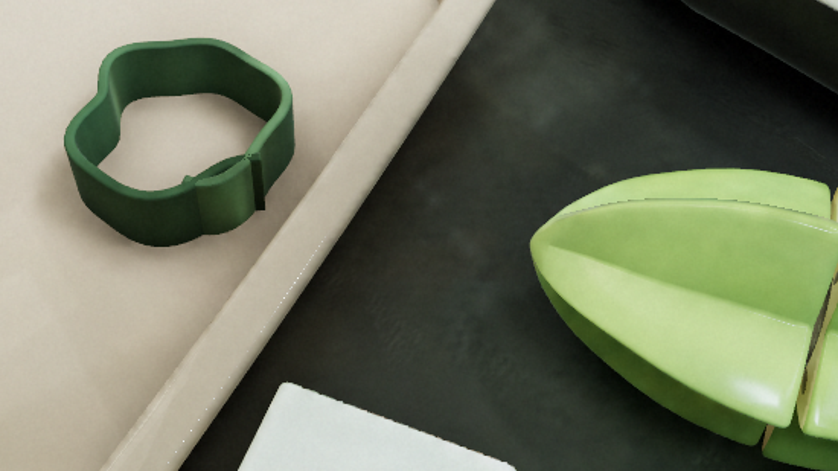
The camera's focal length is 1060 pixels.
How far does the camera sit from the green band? about 22.5 cm
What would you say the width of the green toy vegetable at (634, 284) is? about 4.8 cm
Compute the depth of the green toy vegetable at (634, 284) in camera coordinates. about 17.5 cm
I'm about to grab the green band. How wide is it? about 3.9 cm
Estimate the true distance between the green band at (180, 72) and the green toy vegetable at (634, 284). about 10.6 cm
